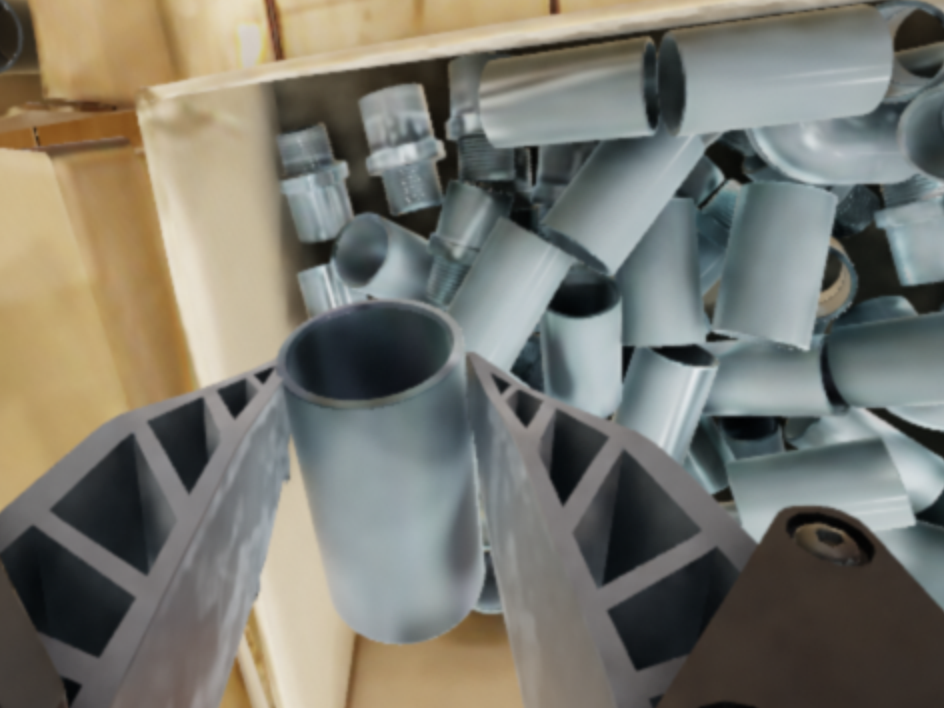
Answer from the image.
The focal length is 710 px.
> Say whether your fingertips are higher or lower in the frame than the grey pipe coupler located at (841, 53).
Lower.
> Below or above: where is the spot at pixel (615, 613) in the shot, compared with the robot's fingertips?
Below.
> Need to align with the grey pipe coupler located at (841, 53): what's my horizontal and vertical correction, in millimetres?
110 mm to the right and 54 mm up.
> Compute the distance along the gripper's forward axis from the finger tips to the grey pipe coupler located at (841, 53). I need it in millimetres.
73 mm.
